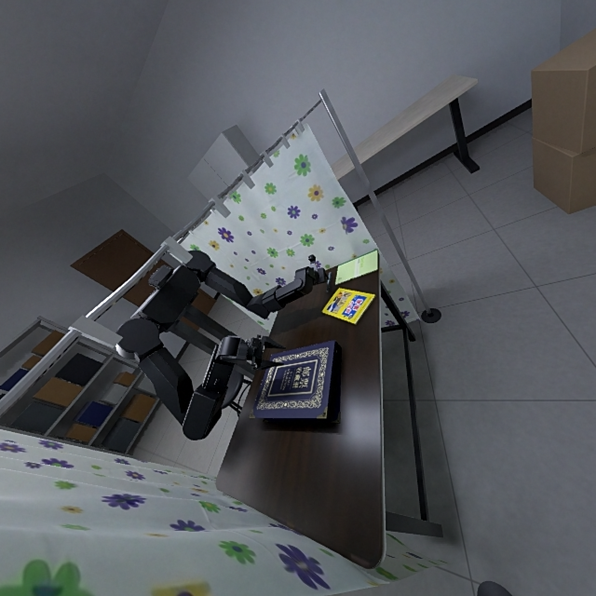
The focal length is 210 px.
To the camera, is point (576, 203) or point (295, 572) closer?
point (295, 572)

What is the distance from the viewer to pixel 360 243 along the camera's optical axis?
1.063 meters

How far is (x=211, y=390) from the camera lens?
0.712m

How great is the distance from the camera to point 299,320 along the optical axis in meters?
1.049

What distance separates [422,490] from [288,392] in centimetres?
67.9

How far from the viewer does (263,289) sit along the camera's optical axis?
147.9 cm

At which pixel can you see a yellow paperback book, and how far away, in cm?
[353,304], 86.5 cm

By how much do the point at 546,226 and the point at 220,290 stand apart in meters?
2.016

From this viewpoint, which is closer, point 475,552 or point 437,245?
point 475,552

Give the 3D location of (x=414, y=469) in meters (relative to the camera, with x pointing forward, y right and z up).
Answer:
(0.998, 0.558, -0.820)

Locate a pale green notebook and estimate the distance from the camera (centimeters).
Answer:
[352, 270], 102.8 centimeters

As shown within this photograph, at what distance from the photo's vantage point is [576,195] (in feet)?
3.971

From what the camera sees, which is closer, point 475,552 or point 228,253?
point 475,552

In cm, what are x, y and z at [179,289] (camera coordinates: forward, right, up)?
(85.6, -48.6, 3.6)

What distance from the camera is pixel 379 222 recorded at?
101.94 inches

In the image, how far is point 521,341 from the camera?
41.39 inches

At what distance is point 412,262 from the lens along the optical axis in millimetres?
1841

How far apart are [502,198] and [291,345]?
6.793 ft

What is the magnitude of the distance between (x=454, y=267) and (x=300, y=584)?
1816mm
